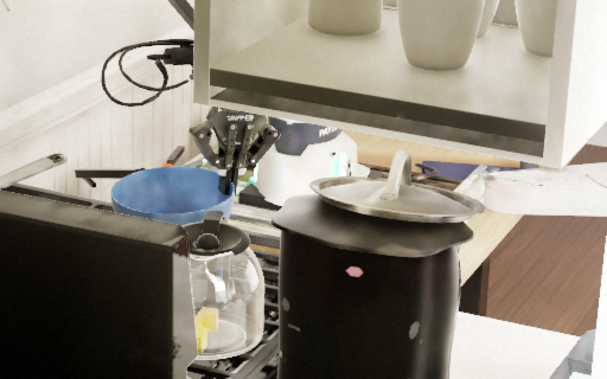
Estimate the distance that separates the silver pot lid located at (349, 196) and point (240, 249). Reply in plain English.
The distance of the silver pot lid located at (349, 196) from point (240, 249) is about 0.9 feet.

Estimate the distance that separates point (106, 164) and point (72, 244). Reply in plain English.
The distance of point (106, 164) from point (72, 244) is about 4.9 feet.

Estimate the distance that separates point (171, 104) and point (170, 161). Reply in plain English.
The distance of point (171, 104) from point (170, 161) is about 2.3 feet.

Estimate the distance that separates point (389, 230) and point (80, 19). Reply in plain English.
The distance of point (389, 230) from point (80, 19) is about 5.0 feet.

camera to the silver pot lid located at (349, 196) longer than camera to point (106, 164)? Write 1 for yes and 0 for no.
0

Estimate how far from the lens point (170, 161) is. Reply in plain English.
From the look of it, point (170, 161) is 9.4 feet from the camera.

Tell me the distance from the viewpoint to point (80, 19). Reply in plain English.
The distance from the camera to point (80, 19) comes out to 10.3 feet.

